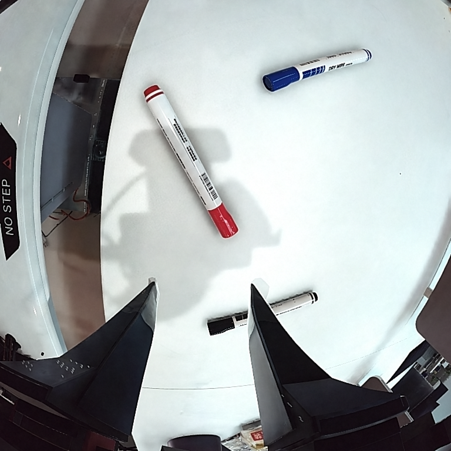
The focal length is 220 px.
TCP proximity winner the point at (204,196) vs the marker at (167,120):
The point at (204,196)
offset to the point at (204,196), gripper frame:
0.6 cm to the left / 1.5 cm up / 9.2 cm forward
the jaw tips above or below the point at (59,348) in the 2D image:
Above
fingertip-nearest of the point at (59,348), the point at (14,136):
The point at (14,136)
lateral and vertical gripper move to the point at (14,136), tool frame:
18.7 cm to the left / 9.2 cm up
